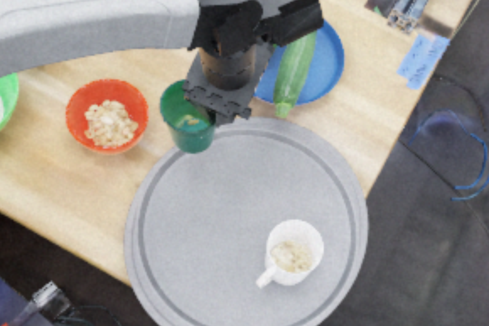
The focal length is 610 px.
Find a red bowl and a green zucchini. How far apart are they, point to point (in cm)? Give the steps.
Red bowl: pixel (125, 93), depth ≈ 87.7 cm
Green zucchini: pixel (300, 58), depth ≈ 92.2 cm
Difference across the image ≈ 25.9 cm
Depth difference = 92.2 - 87.7 = 4.5 cm
Straight-line distance = √(difference across the image² + depth difference²) = √(25.9² + 4.5²) = 26.3 cm
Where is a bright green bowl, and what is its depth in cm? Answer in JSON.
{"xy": [10, 86], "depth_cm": 84.9}
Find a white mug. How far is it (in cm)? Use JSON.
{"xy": [297, 232], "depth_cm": 83.0}
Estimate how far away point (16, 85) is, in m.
0.82
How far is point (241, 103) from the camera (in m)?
0.67
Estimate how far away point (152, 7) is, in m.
0.46
